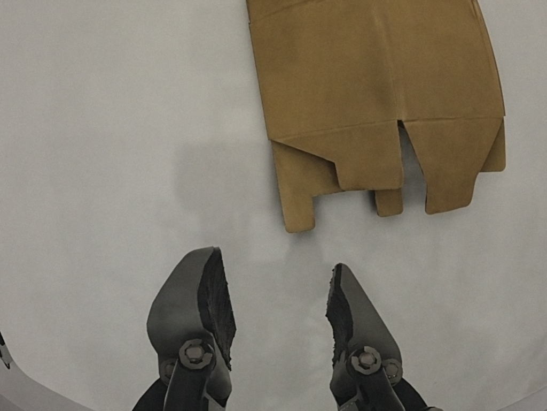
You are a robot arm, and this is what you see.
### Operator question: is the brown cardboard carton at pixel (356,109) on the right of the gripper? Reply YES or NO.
YES

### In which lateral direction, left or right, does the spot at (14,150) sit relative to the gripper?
left

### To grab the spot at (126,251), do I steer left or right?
left

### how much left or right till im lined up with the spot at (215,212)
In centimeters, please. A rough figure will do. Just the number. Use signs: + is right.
-4

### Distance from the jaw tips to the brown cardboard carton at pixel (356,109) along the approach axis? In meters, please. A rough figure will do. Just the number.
0.06

